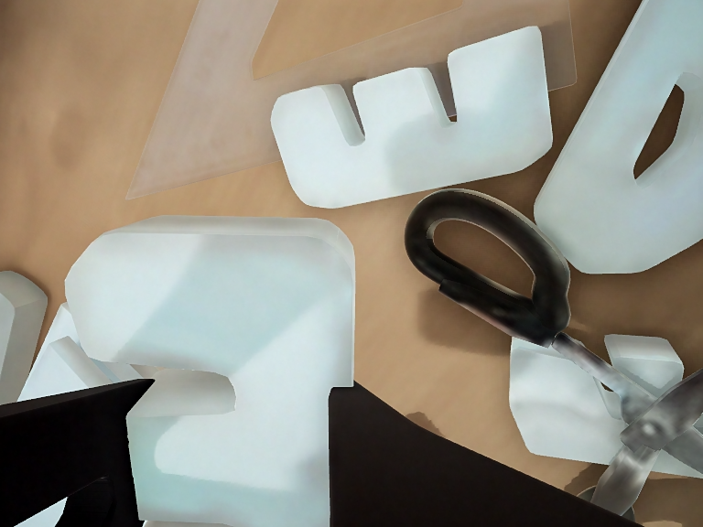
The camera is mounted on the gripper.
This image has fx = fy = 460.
<question>Is it the case that pixel 21,318 lies farther from the camera than pixel 356,150?
A: No B: Yes</question>
<answer>B</answer>
<question>If I'm looking through this camera, how far away is the black scissors near 642,414?
A: 4.3 cm B: 10.6 cm C: 6.8 cm</question>
<answer>B</answer>
<question>Distance from pixel 191,391 to the black scissors near 642,414?
A: 2.6 cm B: 5.1 cm C: 10.0 cm</question>
<answer>C</answer>
